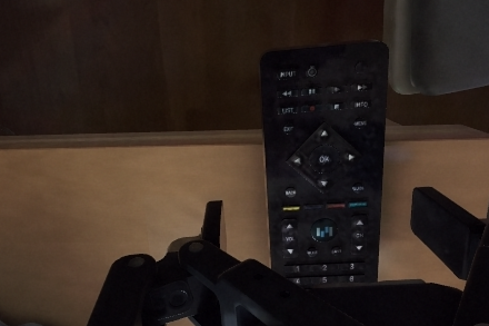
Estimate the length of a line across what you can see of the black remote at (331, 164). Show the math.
True size ≈ 5.5 cm
Opposite edges: (264, 168), (383, 162)
Size in pixels = sqrt((383 - 264)^2 + (168 - 162)^2) = 119 px
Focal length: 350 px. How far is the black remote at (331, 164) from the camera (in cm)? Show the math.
Distance from the camera = focal length * true size / size in pixels = 350 * 5.5 / 119 = 16.2 cm
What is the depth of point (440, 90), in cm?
42.8
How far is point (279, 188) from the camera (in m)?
0.17
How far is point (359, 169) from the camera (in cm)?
16.3
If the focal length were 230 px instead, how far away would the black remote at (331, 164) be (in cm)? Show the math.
Distance from the camera = focal length * true size / size in pixels = 230 * 5.5 / 119 = 10.6 cm
